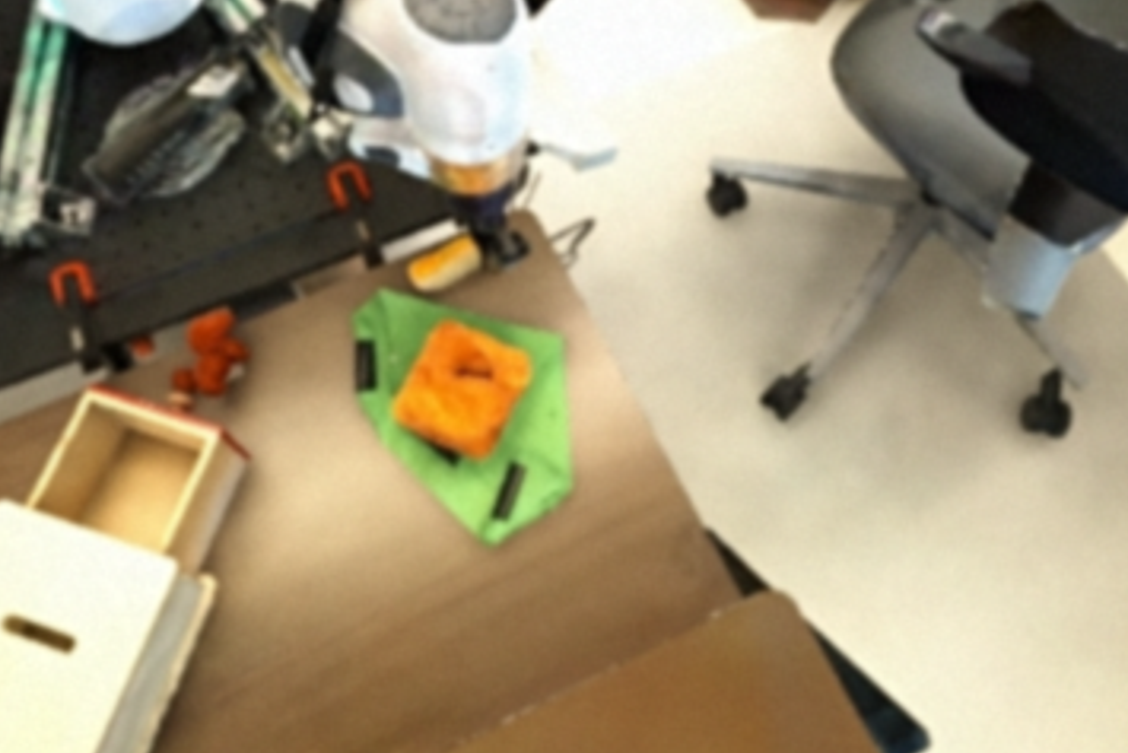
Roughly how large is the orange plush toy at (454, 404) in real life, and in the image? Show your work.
True size ≈ 10.2 cm
Edge pixels: (435, 444), (489, 337)
Apparent size = √((489 − 435)² + (444 − 337)²) = 120 px
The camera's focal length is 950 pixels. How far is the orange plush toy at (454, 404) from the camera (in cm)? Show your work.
Distance from the camera = focal length × true size ÷ apparent size = 950 × 10.2 ÷ 120 = 80.8 cm
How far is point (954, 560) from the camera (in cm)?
144.5
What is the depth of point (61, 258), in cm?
88.1
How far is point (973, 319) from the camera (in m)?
1.617
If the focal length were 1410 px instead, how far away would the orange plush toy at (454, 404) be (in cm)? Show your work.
Distance from the camera = focal length × true size ÷ apparent size = 1410 × 10.2 ÷ 120 = 119.8 cm
